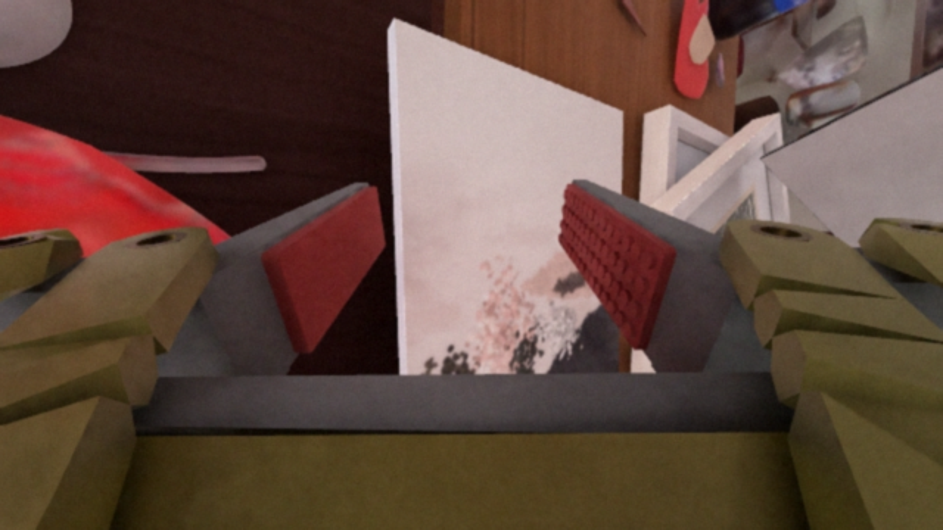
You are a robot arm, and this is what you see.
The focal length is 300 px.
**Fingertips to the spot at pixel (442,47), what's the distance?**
Looks like 11.7 cm.

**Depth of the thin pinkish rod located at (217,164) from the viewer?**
It's roughly 16.1 cm from the lens.

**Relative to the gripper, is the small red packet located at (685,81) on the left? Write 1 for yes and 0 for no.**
0

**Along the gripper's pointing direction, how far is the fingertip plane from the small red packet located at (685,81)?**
Approx. 27.3 cm.

